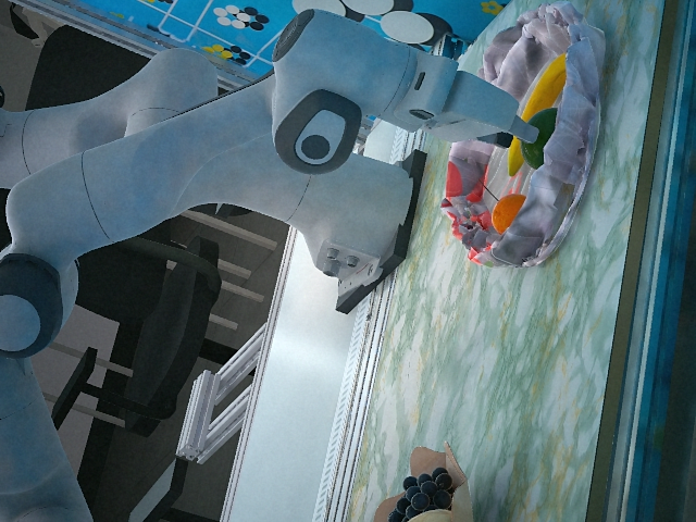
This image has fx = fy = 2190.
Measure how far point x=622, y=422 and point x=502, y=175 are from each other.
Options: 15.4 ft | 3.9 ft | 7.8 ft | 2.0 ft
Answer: 2.0 ft
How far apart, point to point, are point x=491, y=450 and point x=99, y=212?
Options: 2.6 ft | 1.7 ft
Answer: 1.7 ft
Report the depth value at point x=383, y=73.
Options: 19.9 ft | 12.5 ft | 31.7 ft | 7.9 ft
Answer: 7.9 ft
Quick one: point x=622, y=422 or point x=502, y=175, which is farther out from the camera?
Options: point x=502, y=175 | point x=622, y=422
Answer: point x=502, y=175
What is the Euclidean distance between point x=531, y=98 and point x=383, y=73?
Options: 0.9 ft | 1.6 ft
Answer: 0.9 ft
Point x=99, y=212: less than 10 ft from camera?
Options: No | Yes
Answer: Yes
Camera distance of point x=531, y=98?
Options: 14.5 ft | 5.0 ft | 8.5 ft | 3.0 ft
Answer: 8.5 ft
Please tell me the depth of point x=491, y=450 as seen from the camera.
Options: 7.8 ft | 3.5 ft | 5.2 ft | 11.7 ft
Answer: 7.8 ft
